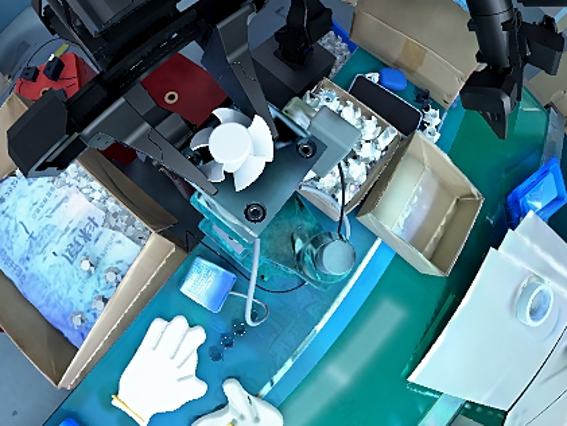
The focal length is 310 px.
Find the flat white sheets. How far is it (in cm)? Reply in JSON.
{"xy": [472, 357], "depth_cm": 42.2}
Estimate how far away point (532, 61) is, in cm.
21.7
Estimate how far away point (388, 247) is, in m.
0.529
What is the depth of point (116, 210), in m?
0.704
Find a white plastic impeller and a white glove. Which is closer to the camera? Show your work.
White plastic impeller: pixel (248, 144), depth: about 16.5 cm
White glove: pixel (163, 388), depth: about 45.1 cm
Depths: 16.5 < 45.1
Closer to the camera: white plastic impeller
